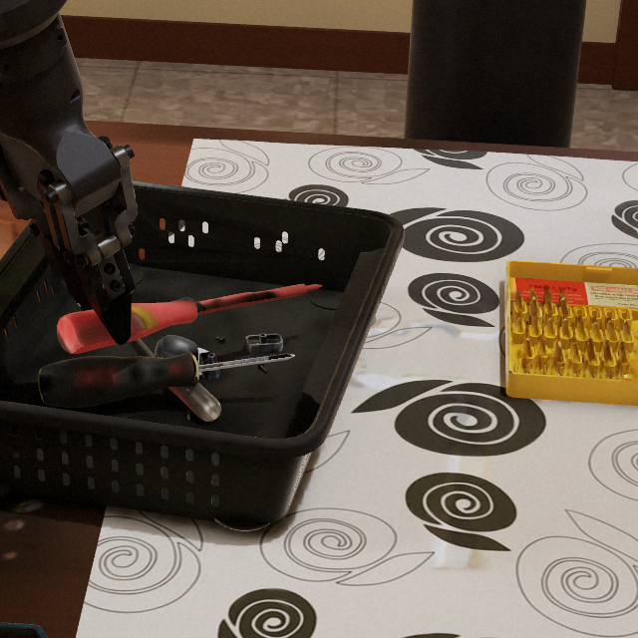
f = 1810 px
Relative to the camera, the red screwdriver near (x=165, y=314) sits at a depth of 35.1 inches.
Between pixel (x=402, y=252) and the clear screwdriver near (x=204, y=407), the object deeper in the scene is pixel (x=402, y=252).
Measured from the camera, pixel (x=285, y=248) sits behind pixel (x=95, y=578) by 8.6 inches.
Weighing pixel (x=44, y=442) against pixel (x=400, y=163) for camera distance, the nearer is pixel (x=44, y=442).
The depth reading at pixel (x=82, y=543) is 32.0 inches.
